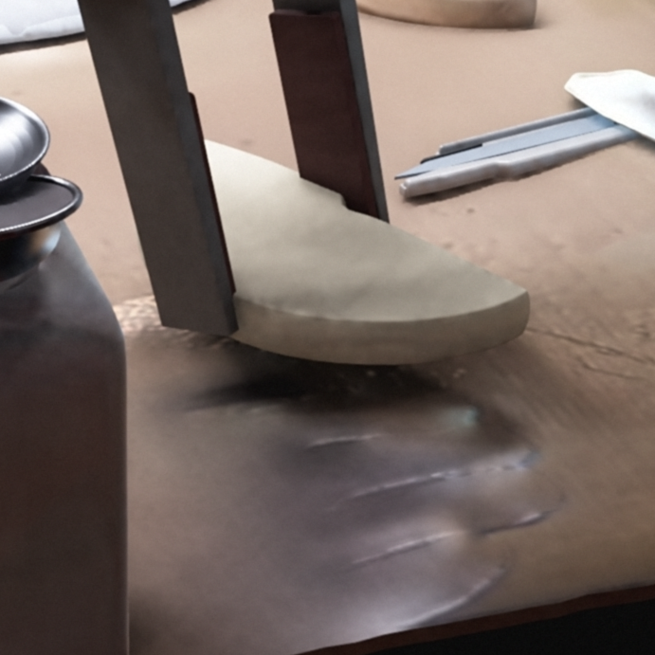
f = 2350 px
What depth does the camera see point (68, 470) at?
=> 40.8 cm.
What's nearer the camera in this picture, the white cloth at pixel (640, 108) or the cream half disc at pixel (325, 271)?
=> The cream half disc.
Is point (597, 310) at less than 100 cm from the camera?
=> Yes.
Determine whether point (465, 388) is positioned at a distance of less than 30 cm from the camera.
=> No.
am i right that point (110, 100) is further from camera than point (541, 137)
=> No.
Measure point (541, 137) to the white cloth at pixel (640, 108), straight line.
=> 3.0 cm.
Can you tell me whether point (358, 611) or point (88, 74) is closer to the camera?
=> Point (358, 611).
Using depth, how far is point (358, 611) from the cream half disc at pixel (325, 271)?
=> 8.9 cm.
